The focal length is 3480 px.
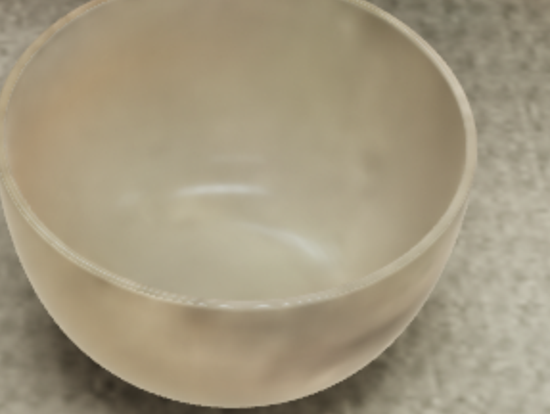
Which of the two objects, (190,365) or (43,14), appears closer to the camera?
(190,365)

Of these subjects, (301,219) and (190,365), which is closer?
(190,365)

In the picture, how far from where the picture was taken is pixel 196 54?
2.910 feet

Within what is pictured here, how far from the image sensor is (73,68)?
2.851 ft

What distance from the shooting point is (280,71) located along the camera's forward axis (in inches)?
35.01

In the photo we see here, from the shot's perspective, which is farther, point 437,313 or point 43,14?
point 43,14

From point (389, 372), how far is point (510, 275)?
0.156 ft

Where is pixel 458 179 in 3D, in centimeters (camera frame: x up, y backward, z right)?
(0.7, -84.1, 4.4)

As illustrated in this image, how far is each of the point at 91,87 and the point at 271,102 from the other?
0.049m

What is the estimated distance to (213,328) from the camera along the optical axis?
2.623 feet

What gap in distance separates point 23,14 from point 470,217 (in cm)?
14.0

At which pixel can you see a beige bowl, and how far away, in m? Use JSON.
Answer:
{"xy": [305, 138], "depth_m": 0.894}

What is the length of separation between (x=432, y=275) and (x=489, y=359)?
55 mm

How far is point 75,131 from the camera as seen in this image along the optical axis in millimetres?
877

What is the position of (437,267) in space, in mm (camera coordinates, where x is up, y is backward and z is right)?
(-14, -826, 39)

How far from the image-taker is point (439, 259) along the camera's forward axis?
2.700 ft

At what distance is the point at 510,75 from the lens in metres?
0.946

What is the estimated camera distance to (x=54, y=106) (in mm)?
868
